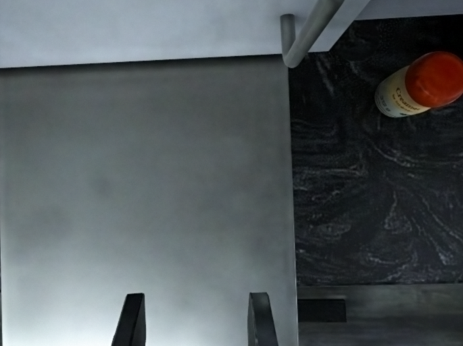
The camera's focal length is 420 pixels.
> Compared with the jaws, is point [126, 96] on the left or the right?
left
> Compared with the jaws, is point [179, 103] on the left or the right?
left
> Compared with the jaws, is point [274, 75] on the left or the right?
right
> What's the approach distance from the fingertips to point [179, 103]?
17.3 cm
> Give the along-axis distance from the fingertip plane to point [126, 96].
17.7 cm
